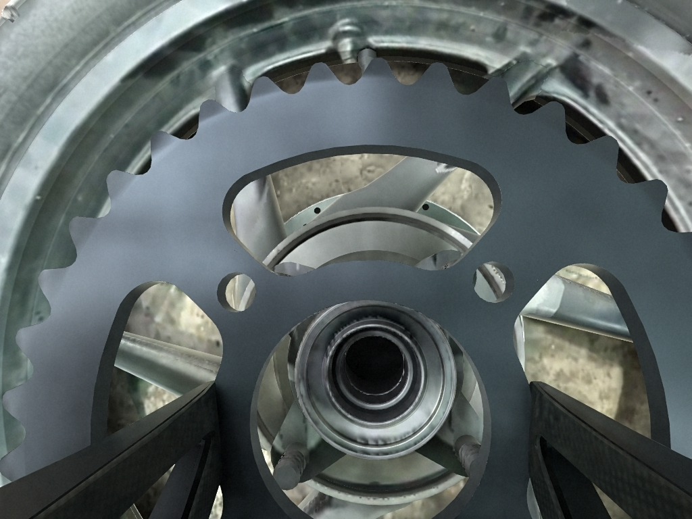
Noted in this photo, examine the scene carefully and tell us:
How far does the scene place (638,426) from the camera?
276 mm

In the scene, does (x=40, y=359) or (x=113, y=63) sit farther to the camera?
(x=113, y=63)

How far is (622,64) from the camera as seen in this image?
0.688 ft

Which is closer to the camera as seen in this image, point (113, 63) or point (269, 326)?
point (269, 326)

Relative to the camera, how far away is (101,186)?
0.243 m

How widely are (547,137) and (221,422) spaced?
11.1 centimetres

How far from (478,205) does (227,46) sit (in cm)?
21.9

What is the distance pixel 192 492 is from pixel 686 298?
12.4cm

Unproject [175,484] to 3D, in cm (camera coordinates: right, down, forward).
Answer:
(-3.8, 5.0, 8.1)

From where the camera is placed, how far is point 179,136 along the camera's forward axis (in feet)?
0.838

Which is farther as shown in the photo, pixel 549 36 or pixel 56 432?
pixel 549 36

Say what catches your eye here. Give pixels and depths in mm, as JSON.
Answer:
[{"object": "black sprocket", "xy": [553, 186], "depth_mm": 94}]

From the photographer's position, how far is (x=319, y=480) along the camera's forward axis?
0.185 metres

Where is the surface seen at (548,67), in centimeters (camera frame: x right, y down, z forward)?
(12.7, -12.1, 23.1)

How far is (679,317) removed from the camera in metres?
0.089

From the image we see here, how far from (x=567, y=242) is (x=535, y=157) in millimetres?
23

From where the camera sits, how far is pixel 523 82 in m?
0.233

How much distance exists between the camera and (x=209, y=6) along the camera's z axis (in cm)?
22.1
